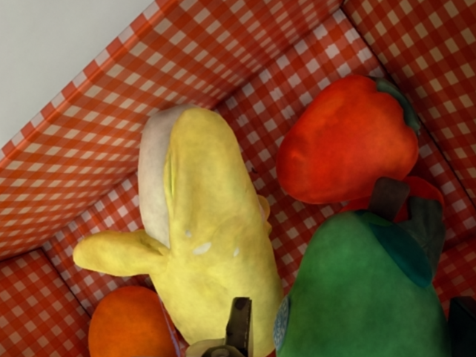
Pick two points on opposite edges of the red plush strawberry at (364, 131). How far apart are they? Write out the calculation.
Real size ≈ 5.6 cm
Edge pixels: (309, 203), (398, 89)
Size in pixels = √((398 − 309)² + (203 − 89)²) = 145 px
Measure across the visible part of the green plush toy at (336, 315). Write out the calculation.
Real size ≈ 6.1 cm
Edge pixels: (272, 333), (434, 288)
Size in pixels = √((434 − 272)² + (333 − 288)²) = 168 px
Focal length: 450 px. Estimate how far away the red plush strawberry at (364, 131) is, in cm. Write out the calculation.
Depth = focal length × real size ÷ size in pixels = 450 × 5.6 ÷ 145 = 17.4 cm
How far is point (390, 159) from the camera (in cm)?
17.1
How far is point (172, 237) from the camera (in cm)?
17.2
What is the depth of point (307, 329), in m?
0.151
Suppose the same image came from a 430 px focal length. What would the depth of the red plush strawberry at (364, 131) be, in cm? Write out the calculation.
Depth = focal length × real size ÷ size in pixels = 430 × 5.6 ÷ 145 = 16.6 cm
